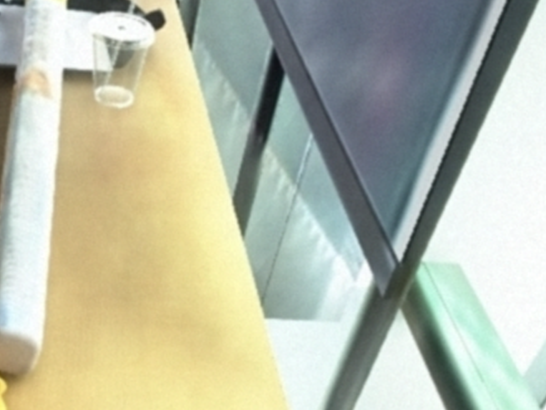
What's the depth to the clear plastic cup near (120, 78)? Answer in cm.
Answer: about 118.3 cm
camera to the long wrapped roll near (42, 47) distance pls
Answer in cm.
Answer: about 113.8 cm
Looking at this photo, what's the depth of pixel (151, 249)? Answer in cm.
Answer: about 96.9 cm
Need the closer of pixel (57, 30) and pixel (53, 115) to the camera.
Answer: pixel (53, 115)
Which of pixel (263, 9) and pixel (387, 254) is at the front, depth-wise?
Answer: pixel (387, 254)
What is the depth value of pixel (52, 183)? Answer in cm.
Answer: about 92.9 cm
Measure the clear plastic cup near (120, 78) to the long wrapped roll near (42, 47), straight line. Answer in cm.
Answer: about 11.8 cm
